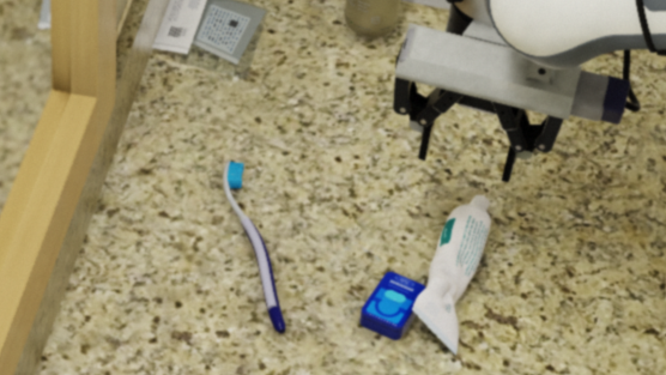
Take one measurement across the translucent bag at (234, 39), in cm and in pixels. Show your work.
Actual size: about 5.9 cm
Endpoints: (197, 27), (256, 46)
Size in pixels = sqrt((256 - 197)^2 + (46 - 27)^2) = 62 px
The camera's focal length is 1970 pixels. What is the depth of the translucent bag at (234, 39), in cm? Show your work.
Depth = focal length * actual size / size in pixels = 1970 * 5.9 / 62 = 187.5 cm
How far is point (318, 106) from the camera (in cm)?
182.4
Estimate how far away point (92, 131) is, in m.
1.599
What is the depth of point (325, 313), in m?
1.647
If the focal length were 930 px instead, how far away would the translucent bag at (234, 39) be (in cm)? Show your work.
Depth = focal length * actual size / size in pixels = 930 * 5.9 / 62 = 88.5 cm
